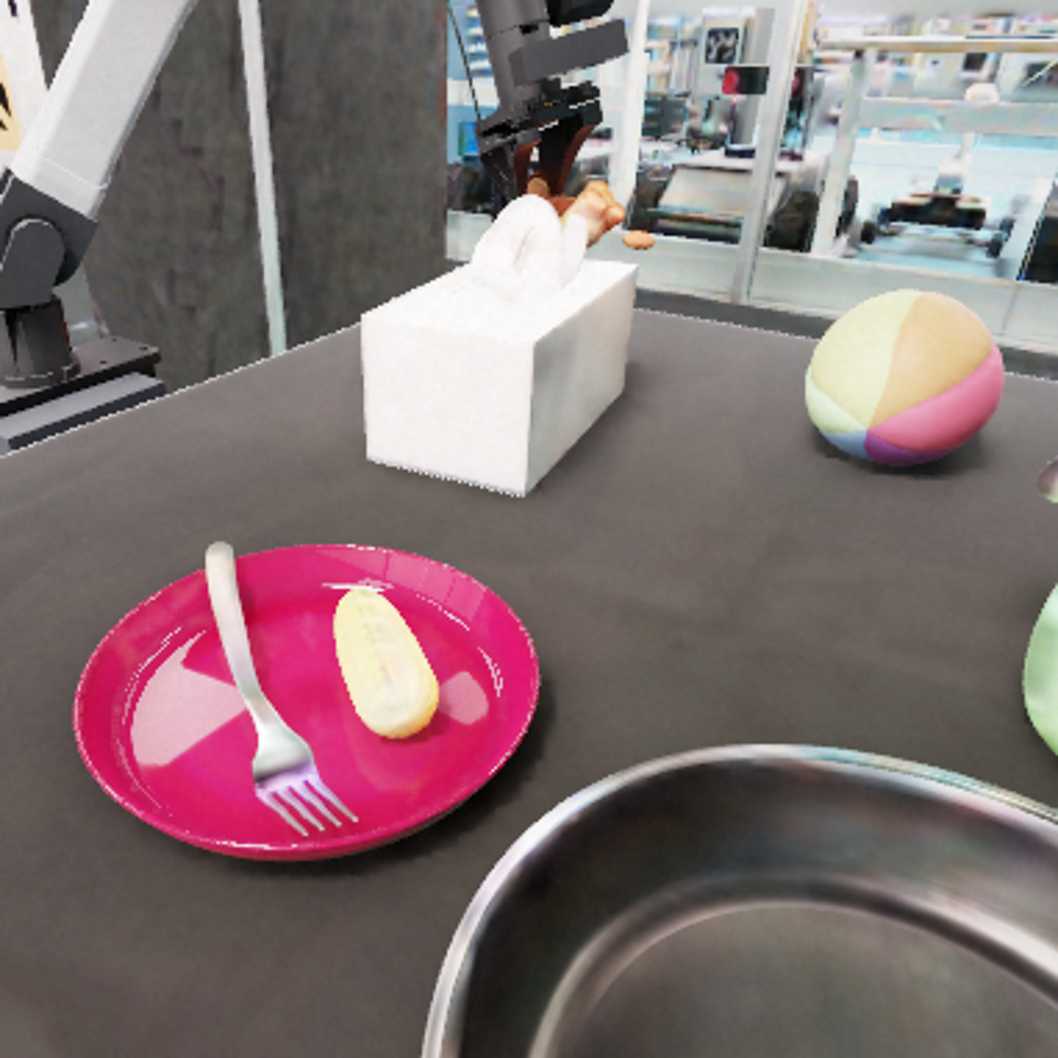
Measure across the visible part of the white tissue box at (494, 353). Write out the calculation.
Actual span ≈ 14.9 cm
Opposite edges: (422, 286), (582, 435)
Span in pixels = √((582 - 422)² + (435 - 286)²) = 219 px
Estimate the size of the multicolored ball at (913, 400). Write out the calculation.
Actual span ≈ 10.6 cm
Opposite edges: (864, 302), (941, 456)
Span in pixels = √((941 - 864)² + (456 - 302)²) = 172 px
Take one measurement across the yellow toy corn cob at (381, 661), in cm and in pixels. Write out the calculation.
Actual span ≈ 3.3 cm
Opposite edges: (344, 680), (417, 644)
Span in pixels = √((417 - 344)² + (680 - 644)²) = 81 px
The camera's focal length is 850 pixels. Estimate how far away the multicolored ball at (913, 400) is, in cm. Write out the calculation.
Distance = focal length × actual span / span in pixels = 850 × 10.6 / 172 = 52.4 cm
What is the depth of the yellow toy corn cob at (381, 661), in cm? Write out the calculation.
Distance = focal length × actual span / span in pixels = 850 × 3.3 / 81 = 34.6 cm
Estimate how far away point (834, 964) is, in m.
0.259
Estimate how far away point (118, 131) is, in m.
0.615
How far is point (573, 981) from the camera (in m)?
0.254
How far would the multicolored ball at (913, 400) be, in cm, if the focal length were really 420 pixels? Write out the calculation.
Distance = focal length × actual span / span in pixels = 420 × 10.6 / 172 = 25.9 cm
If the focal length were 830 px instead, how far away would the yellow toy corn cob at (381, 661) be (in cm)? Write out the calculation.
Distance = focal length × actual span / span in pixels = 830 × 3.3 / 81 = 33.8 cm
